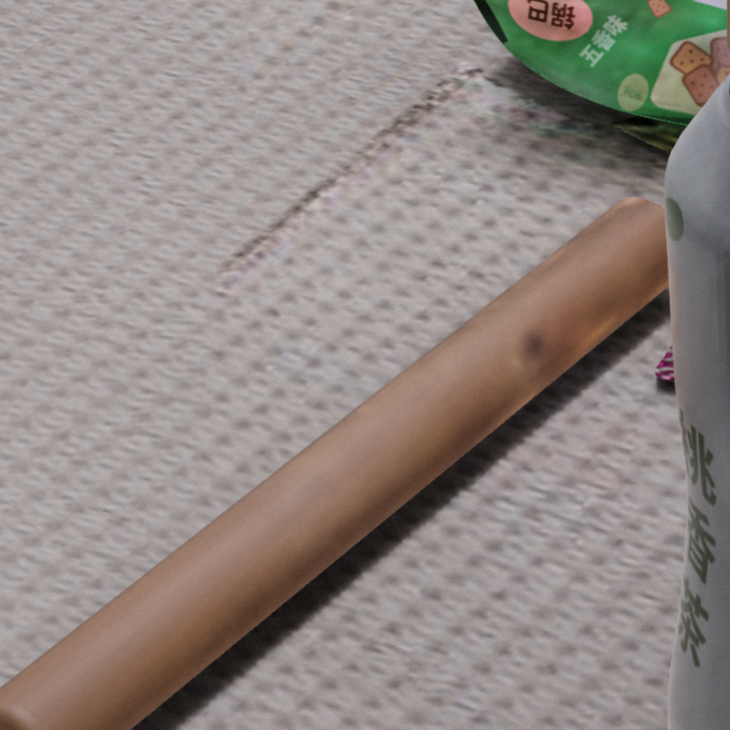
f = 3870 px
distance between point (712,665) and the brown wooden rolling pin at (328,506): 13 cm
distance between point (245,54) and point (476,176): 9 cm
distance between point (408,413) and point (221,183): 16 cm
